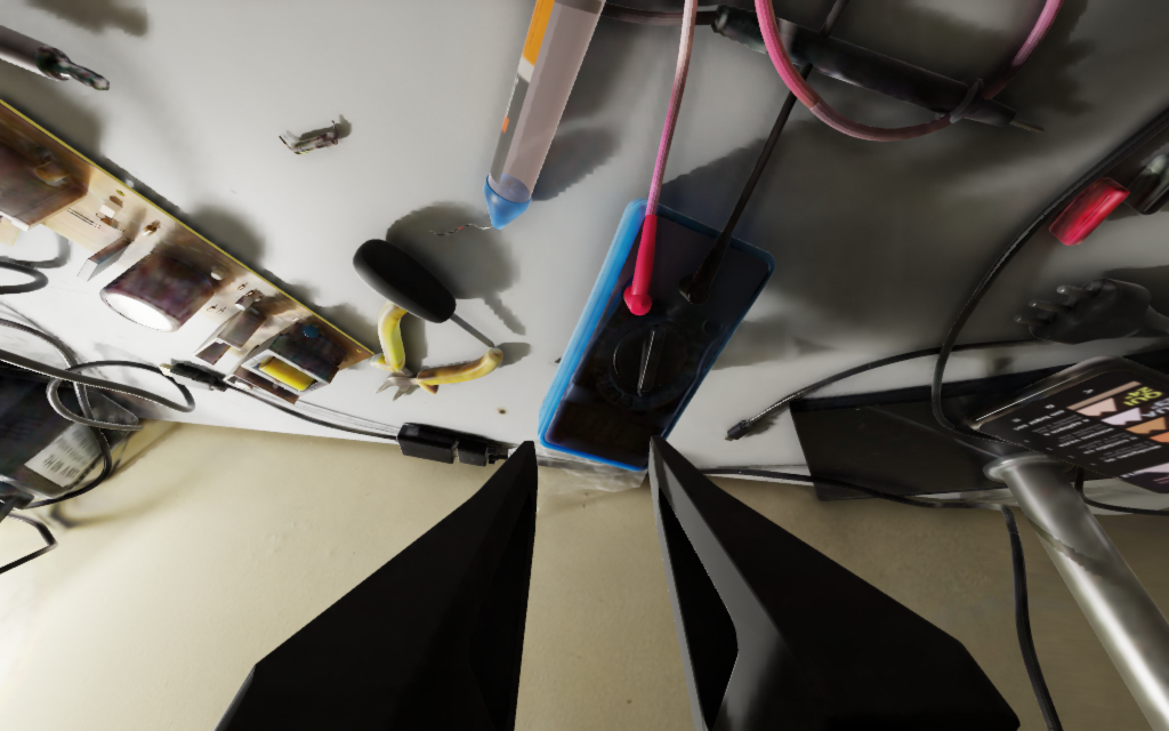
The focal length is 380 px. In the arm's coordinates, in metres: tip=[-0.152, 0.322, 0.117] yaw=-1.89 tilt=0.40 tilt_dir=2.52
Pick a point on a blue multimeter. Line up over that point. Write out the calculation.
Blue multimeter: pixel (670, 273)
Spot straight below the gripper: (607, 299)
Error right in the picture ≈ 0.026 m
Error up in the picture ≈ 0.008 m
Picture right, in the arm's axes = (cos(yaw), sin(yaw)) = (cos(-1.89), sin(-1.89)) = (-0.314, -0.949)
Picture up, in the arm's axes = (-sin(yaw), cos(yaw)) = (0.949, -0.314)
Move = error right · picture right + error up · picture up = 0.026 · (-0.314, -0.949) + 0.008 · (0.949, -0.314) = (-0.001, -0.027) m
Target = tip + move = (-0.152, 0.322) + (-0.001, -0.027) = (-0.153, 0.295) m
Distance to move = √((-0.001)² + (-0.027)²) = 0.027 m
Lined up before moving (within 0.02 m)? 0.027 ≥ 0.02, so no
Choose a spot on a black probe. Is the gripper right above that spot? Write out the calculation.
Black probe: pixel (942, 94)
Spot straight below the gripper: (607, 299)
Error right in the picture ≈ 0.102 m
Error up in the picture ≈ 0.064 m
Picture right, in the arm's axes = (cos(yaw), sin(yaw)) = (cos(-1.89), sin(-1.89)) = (-0.314, -0.949)
Picture up, in the arm's axes = (-sin(yaw), cos(yaw)) = (0.949, -0.314)
Move = error right · picture right + error up · picture up = 0.102 · (-0.314, -0.949) + 0.064 · (0.949, -0.314) = (0.029, -0.117) m
Target = tip + move = (-0.152, 0.322) + (0.029, -0.117) = (-0.123, 0.205) m
Distance to move = √(0.029² + (-0.117)²) = 0.121 m
Lined up (within 0.02 m)? 0.121 ≥ 0.02, so no
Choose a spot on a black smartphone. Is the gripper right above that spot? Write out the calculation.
Black smartphone: pixel (1079, 424)
Spot straight below the gripper: (607, 299)
Error right in the picture ≈ 0.278 m
Error up in the picture ≈ -0.095 m
Picture right, in the arm's axes = (cos(yaw), sin(yaw)) = (cos(-1.89), sin(-1.89)) = (-0.314, -0.949)
Picture up, in the arm's axes = (-sin(yaw), cos(yaw)) = (0.949, -0.314)
Move = error right · picture right + error up · picture up = 0.278 · (-0.314, -0.949) + (-0.095) · (0.949, -0.314) = (-0.177, -0.234) m
Target = tip + move = (-0.152, 0.322) + (-0.177, -0.234) = (-0.329, 0.088) m
Distance to move = √((-0.177)² + (-0.234)²) = 0.293 m
Lined up (within 0.02 m)? 0.293 ≥ 0.02, so no
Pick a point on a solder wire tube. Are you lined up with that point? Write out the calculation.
Solder wire tube: pixel (533, 125)
Spot straight below the gripper: (607, 299)
Error right in the picture ≈ -0.028 m
Error up in the picture ≈ 0.057 m
Picture right, in the arm's axes = (cos(yaw), sin(yaw)) = (cos(-1.89), sin(-1.89)) = (-0.314, -0.949)
Picture up, in the arm's axes = (-sin(yaw), cos(yaw)) = (0.949, -0.314)
Move = error right · picture right + error up · picture up = -0.028 · (-0.314, -0.949) + 0.057 · (0.949, -0.314) = (0.063, 0.009) m
Target = tip + move = (-0.152, 0.322) + (0.063, 0.009) = (-0.089, 0.331) m
Distance to move = √(0.063² + 0.009²) = 0.064 m
Lined up (within 0.02 m)? 0.064 ≥ 0.02, so no
